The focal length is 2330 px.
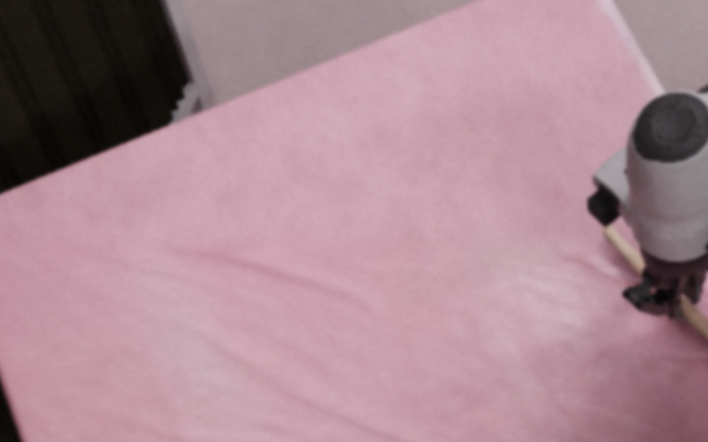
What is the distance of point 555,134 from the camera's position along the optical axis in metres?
2.494

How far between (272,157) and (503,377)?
36.9cm

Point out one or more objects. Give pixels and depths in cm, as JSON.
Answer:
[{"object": "wooden stick", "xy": [687, 309], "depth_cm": 234.0}]

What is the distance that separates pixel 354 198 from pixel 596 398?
0.350 meters

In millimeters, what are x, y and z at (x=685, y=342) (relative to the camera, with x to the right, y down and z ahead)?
(334, 122, 2353)

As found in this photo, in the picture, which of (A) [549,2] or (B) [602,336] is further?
(A) [549,2]

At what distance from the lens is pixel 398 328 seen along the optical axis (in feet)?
7.884

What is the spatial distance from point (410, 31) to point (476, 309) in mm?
356

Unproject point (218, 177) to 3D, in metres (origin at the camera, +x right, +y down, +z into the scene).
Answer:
(-0.147, -0.047, 2.523)

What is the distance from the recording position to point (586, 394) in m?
2.339

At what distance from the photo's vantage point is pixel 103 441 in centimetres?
238.3

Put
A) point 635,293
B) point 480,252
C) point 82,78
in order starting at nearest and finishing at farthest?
point 635,293, point 480,252, point 82,78

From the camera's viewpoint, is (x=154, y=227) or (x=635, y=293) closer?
(x=635, y=293)

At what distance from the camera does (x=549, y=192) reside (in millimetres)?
2459

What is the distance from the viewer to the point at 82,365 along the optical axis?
7.972 feet

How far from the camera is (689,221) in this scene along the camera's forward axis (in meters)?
2.127

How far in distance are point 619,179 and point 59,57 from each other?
3.289 feet

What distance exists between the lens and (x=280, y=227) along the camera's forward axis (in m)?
2.481
